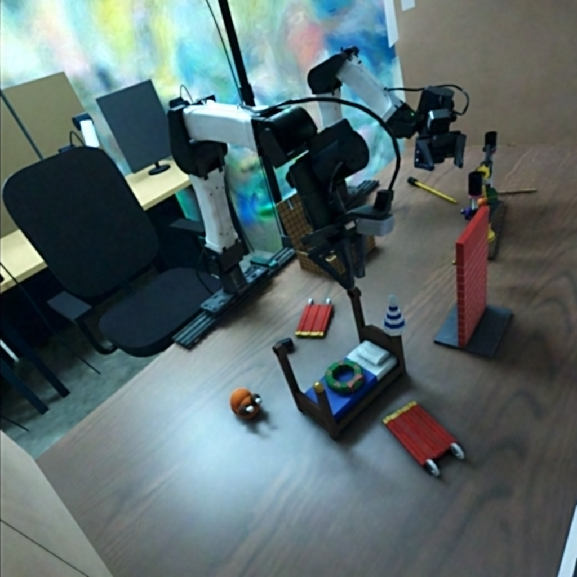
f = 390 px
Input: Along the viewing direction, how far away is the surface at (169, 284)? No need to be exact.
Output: 177 centimetres
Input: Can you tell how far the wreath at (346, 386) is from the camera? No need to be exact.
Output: 64 centimetres
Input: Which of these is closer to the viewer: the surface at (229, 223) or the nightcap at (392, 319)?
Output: the nightcap at (392, 319)
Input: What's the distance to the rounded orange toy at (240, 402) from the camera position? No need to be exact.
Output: 70 centimetres
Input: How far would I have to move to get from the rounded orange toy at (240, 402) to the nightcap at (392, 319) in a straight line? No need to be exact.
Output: 31 centimetres
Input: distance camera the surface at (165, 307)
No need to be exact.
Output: 162 centimetres
